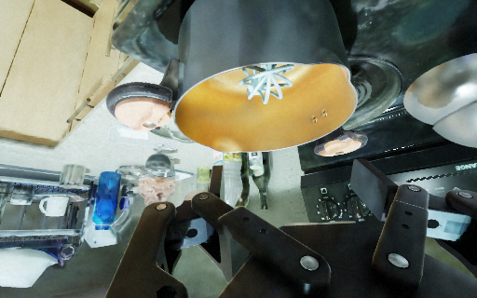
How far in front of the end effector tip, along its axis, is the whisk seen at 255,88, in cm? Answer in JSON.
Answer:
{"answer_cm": 6}
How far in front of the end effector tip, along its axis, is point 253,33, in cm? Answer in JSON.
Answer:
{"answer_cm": 8}
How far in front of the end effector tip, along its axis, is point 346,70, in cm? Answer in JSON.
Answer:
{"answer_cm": 7}
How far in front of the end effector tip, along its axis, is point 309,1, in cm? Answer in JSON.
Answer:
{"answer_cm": 12}
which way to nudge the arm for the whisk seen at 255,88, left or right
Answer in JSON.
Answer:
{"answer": "left"}
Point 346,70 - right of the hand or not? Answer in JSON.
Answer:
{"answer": true}
